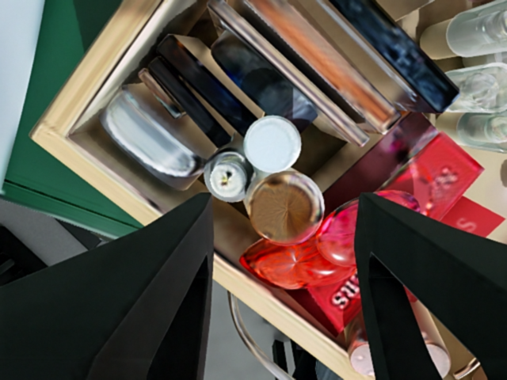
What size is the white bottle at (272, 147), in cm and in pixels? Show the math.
True size ≈ 1.7 cm
Edges: (272, 115), (272, 172)
Apparent size = 172 - 115 = 57 px
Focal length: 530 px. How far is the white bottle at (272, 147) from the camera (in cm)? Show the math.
Distance = focal length · true size / apparent size = 530 · 1.7 / 57 = 15.8 cm
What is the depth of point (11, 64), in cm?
25.3
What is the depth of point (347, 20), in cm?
16.6
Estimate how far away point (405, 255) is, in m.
0.081
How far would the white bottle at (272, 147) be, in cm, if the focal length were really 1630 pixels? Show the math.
Distance = focal length · true size / apparent size = 1630 · 1.7 / 57 = 48.6 cm
